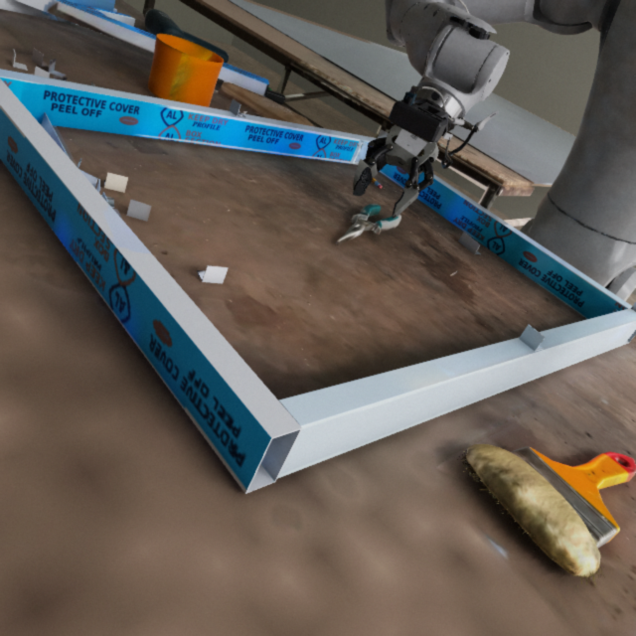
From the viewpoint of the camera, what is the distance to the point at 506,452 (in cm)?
49.0

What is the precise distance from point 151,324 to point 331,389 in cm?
14.2

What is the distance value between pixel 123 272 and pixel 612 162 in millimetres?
890

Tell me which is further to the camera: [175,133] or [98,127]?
[175,133]

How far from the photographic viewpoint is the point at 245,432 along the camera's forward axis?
14.74 inches

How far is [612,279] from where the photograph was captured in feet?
3.657

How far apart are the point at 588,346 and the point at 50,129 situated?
2.342 feet

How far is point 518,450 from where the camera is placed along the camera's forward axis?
51.8 centimetres

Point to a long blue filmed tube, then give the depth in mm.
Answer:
(64, 6), 1097 mm

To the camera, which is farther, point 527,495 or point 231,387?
point 527,495

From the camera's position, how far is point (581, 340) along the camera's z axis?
0.713m

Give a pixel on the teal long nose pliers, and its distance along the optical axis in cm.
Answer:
(353, 230), 82.8 cm

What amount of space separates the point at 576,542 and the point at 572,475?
10.2cm

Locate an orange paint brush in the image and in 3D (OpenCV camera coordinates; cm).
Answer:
(522, 485), at (15.6, 12.8, 45.5)

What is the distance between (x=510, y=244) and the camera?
3.327 feet

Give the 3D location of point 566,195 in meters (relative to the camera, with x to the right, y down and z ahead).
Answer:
(0.458, -0.226, 1.094)

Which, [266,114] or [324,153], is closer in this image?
[324,153]

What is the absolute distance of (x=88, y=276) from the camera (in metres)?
0.507

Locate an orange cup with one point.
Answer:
(180, 81)

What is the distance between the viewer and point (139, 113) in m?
0.810

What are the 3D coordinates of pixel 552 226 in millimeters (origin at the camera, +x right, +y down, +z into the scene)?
(436, -171, 1109)
